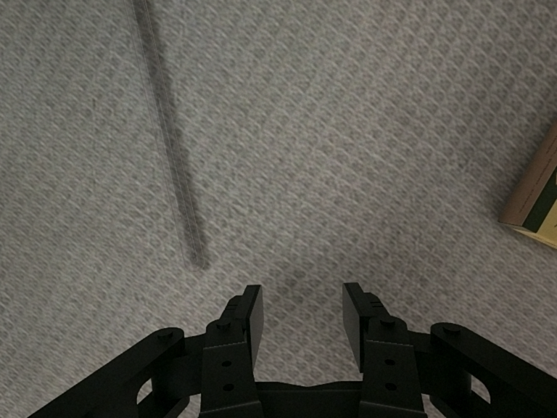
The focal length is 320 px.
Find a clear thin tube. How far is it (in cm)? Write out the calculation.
Pixel: (156, 101)
Opposite edges: (154, 137), (175, 132)
Apparent span = sqrt((175 - 154)^2 + (137 - 132)^2) = 22 px
Real span ≈ 1.3 cm
Depth = focal length * real span / apparent span = 320 * 1.3 / 22 = 18.9 cm
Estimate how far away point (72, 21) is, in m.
0.206
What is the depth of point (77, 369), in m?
0.232
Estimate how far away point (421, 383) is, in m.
0.100
